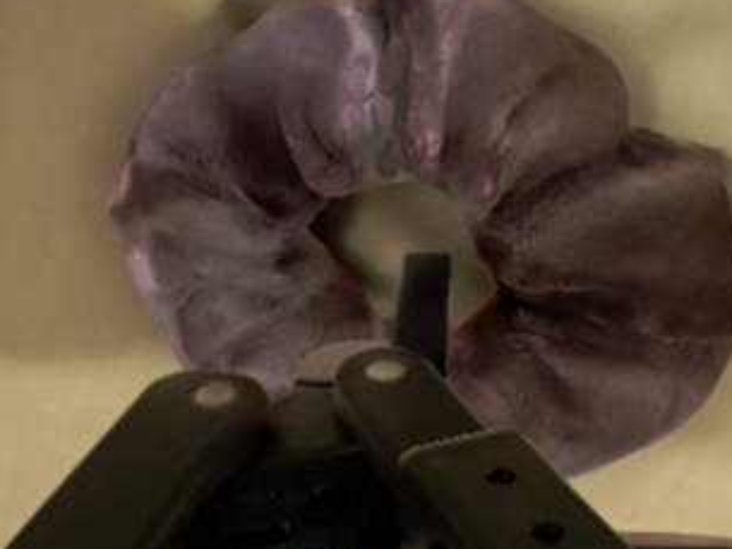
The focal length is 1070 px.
Q: What's the distance to the mauve scrunchie at (517, 125) from the camera position?
(A) 286mm
(B) 161mm
A: B
Q: What's the distance to the surface at (241, 454) from the camera position?
(A) 114mm
(B) 229mm
(C) 458mm
A: A
Q: What's the distance to the surface at (34, 68) from the camera position?
(A) 376mm
(B) 181mm
A: B
